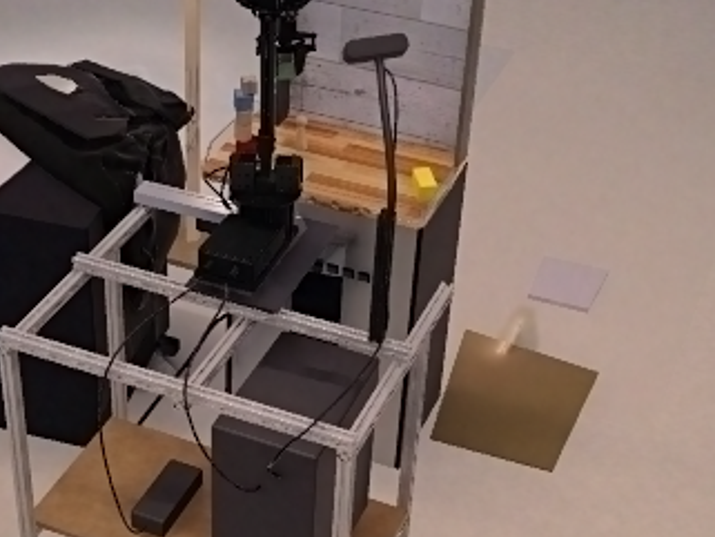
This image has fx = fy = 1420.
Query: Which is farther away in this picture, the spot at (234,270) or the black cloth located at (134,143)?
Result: black cloth located at (134,143)
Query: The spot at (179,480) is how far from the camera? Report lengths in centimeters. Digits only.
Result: 223
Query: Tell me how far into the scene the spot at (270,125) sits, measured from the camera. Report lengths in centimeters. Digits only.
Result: 207
